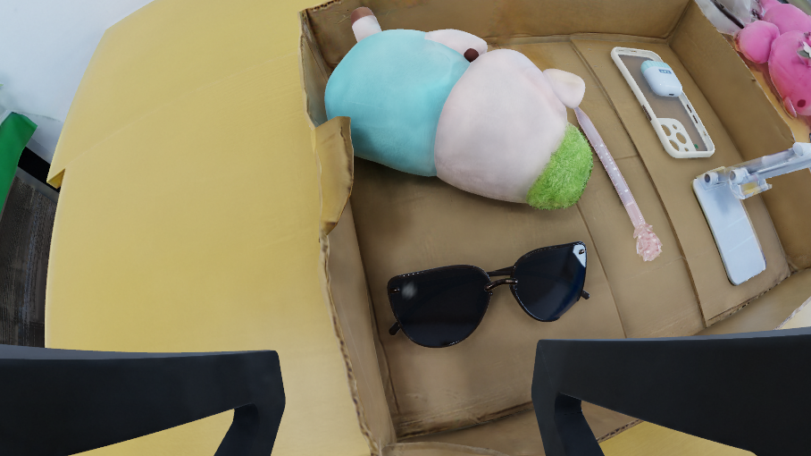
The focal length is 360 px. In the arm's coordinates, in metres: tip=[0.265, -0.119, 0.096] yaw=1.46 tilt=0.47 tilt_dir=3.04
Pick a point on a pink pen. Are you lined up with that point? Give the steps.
Pink pen: at (645, 245)
Where the gripper would land: (418, 371)
Offset right in the picture ~ 0.177 m
Offset up in the picture ~ 0.087 m
Picture right, in the arm's axes = (cos(yaw), sin(yaw)) = (cos(1.46), sin(1.46)) = (0.111, 0.994)
Picture up, in the arm's axes = (-sin(yaw), cos(yaw)) = (-0.994, 0.111)
Move = offset right * picture right + offset up * picture up = 0.177 * (0.111, 0.994) + 0.087 * (-0.994, 0.111) = (-0.067, 0.186) m
New position = tip + move = (0.265, -0.119) + (-0.067, 0.186) = (0.198, 0.067) m
Distance to move = sqrt((-0.067)**2 + 0.186**2) = 0.198 m
Lined up (within 0.02 m)? 0.198 >= 0.02, so no
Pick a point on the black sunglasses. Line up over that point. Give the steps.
Black sunglasses: at (544, 274)
Where the gripper would land: (418, 371)
Offset right in the picture ~ 0.083 m
Offset up in the picture ~ 0.060 m
Picture right, in the arm's axes = (cos(yaw), sin(yaw)) = (cos(1.46), sin(1.46)) = (0.111, 0.994)
Picture up, in the arm's axes = (-sin(yaw), cos(yaw)) = (-0.994, 0.111)
Move = offset right * picture right + offset up * picture up = 0.083 * (0.111, 0.994) + 0.060 * (-0.994, 0.111) = (-0.050, 0.089) m
New position = tip + move = (0.265, -0.119) + (-0.050, 0.089) = (0.215, -0.030) m
Distance to move = sqrt((-0.050)**2 + 0.089**2) = 0.102 m
Lined up to begin with (within 0.02 m)? 0.102 >= 0.02, so no
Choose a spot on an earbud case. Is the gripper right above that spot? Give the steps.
Earbud case: at (656, 71)
Where the gripper would land: (418, 371)
Offset right in the picture ~ 0.254 m
Offset up in the picture ~ 0.286 m
Picture right, in the arm's axes = (cos(yaw), sin(yaw)) = (cos(1.46), sin(1.46)) = (0.111, 0.994)
Picture up, in the arm's axes = (-sin(yaw), cos(yaw)) = (-0.994, 0.111)
Move = offset right * picture right + offset up * picture up = 0.254 * (0.111, 0.994) + 0.286 * (-0.994, 0.111) = (-0.256, 0.284) m
New position = tip + move = (0.265, -0.119) + (-0.256, 0.284) = (0.009, 0.165) m
Distance to move = sqrt((-0.256)**2 + 0.284**2) = 0.382 m
Lined up (within 0.02 m)? 0.382 >= 0.02, so no
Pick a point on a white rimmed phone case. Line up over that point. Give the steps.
White rimmed phone case: at (667, 113)
Where the gripper would land: (418, 371)
Offset right in the picture ~ 0.265 m
Offset up in the picture ~ 0.245 m
Picture right, in the arm's axes = (cos(yaw), sin(yaw)) = (cos(1.46), sin(1.46)) = (0.111, 0.994)
Picture up, in the arm's axes = (-sin(yaw), cos(yaw)) = (-0.994, 0.111)
Move = offset right * picture right + offset up * picture up = 0.265 * (0.111, 0.994) + 0.245 * (-0.994, 0.111) = (-0.214, 0.291) m
New position = tip + move = (0.265, -0.119) + (-0.214, 0.291) = (0.051, 0.172) m
Distance to move = sqrt((-0.214)**2 + 0.291**2) = 0.361 m
Lined up to begin with (within 0.02 m)? 0.361 >= 0.02, so no
